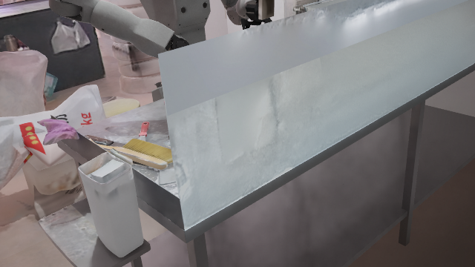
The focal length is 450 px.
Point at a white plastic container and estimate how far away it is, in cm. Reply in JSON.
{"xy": [120, 227], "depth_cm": 118.3}
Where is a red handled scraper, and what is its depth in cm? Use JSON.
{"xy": [143, 127], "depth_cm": 161.9}
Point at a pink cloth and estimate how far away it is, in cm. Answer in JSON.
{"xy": [64, 130], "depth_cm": 140.0}
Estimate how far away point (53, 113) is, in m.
2.57
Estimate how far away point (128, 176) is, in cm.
115.7
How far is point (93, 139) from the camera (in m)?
1.54
